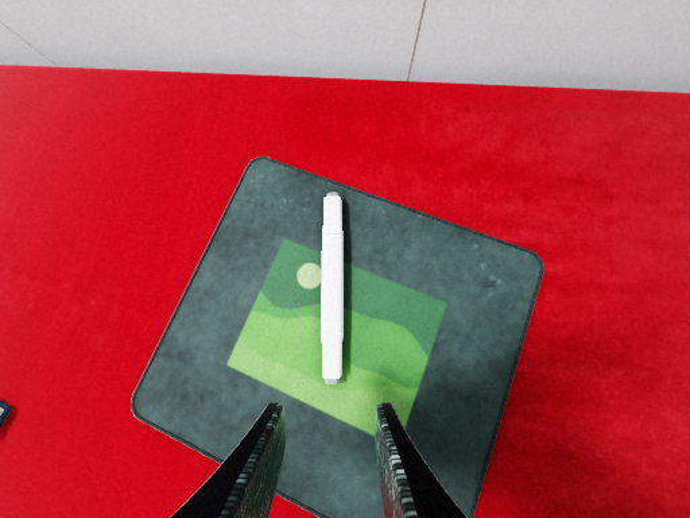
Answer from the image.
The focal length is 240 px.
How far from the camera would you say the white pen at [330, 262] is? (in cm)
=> Roughly 19.0cm from the viewpoint.
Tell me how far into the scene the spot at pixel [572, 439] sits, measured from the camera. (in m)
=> It's about 0.175m away.
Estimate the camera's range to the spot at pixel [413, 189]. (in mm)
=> About 215mm from the camera.
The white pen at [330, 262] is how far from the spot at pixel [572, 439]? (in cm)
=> Best guess: 22.2cm.
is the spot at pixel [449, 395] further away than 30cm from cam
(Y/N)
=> N
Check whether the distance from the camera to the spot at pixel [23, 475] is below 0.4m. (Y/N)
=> Y
